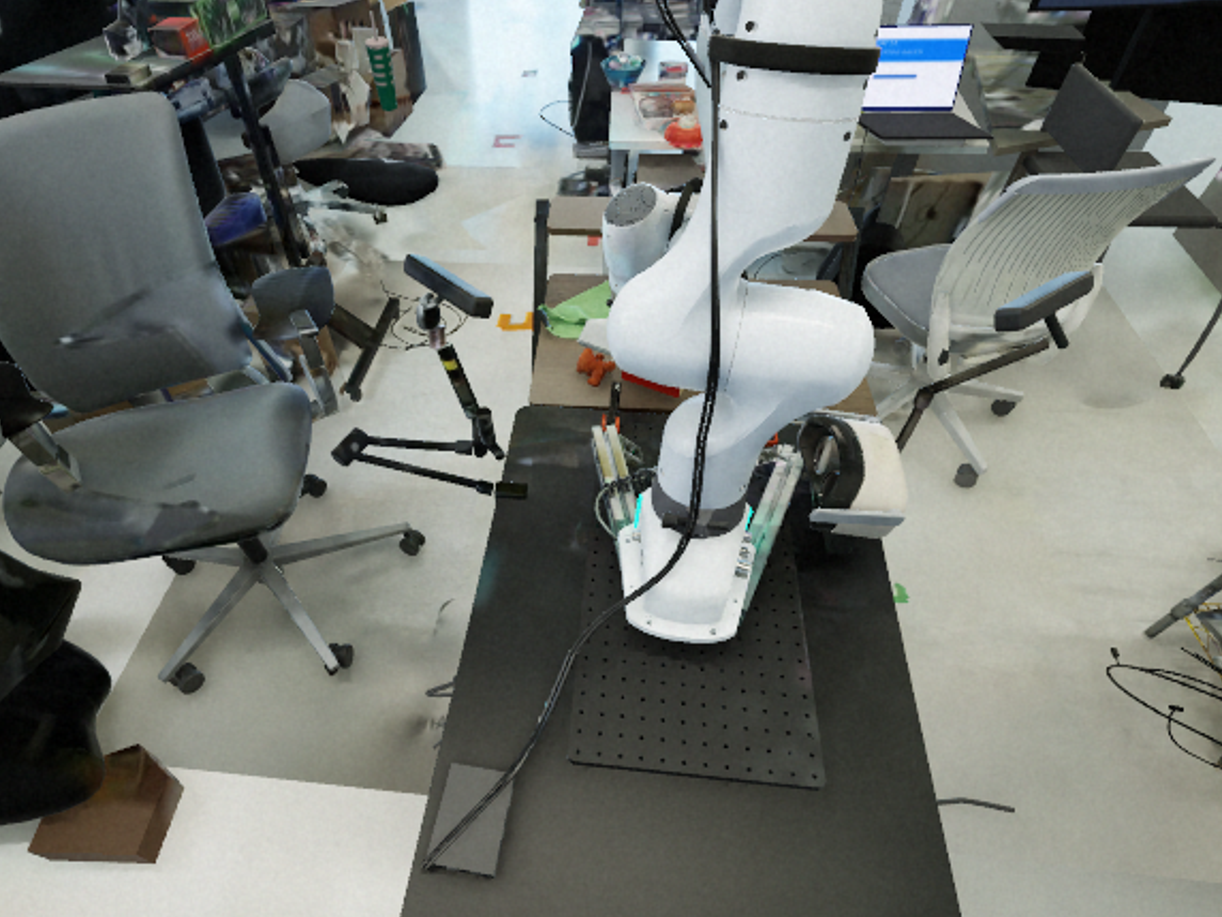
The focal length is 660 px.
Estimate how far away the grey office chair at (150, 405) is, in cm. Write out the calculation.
True size ≈ 77.9 cm
Endpoints: (11, 536), (298, 267)
Size in pixels = √((298 - 11)² + (536 - 267)²) = 393 px
Depth = focal length · true size / size in pixels = 660 · 77.9 / 393 = 130.8 cm
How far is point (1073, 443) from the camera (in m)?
2.096
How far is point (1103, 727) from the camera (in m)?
1.542
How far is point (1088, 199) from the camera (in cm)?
140.3
